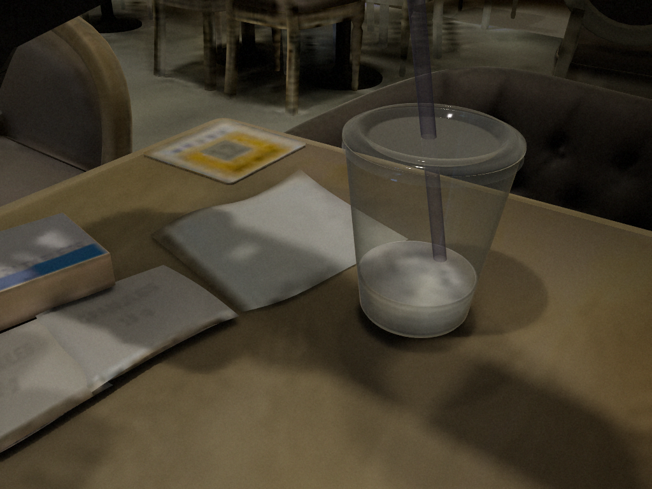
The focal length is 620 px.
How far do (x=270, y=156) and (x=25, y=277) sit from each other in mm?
255

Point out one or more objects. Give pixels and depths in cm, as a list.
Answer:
- white folded napkin (248, 248): 40.7 cm
- translucent straw (424, 62): 28.8 cm
- clear cup (418, 244): 30.2 cm

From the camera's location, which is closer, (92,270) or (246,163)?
(92,270)

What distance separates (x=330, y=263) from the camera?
0.401 m

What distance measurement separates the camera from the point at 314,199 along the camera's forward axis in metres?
0.466

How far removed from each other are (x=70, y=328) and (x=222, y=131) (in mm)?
302

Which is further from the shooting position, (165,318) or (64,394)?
(165,318)

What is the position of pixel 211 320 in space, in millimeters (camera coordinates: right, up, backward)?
(-63, -42, -344)

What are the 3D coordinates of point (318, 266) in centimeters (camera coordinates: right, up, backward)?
(-0.5, -1.4, -39.7)

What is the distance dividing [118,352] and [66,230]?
0.369 feet

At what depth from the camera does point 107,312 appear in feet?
1.156

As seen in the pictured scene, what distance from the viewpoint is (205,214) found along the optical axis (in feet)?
1.432

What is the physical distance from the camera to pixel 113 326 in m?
0.342

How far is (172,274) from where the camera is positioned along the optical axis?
1.260 ft

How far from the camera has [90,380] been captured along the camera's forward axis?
0.303 m

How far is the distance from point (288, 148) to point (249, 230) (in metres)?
0.160

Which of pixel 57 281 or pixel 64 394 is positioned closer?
pixel 64 394

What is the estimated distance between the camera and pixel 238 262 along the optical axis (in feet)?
1.294
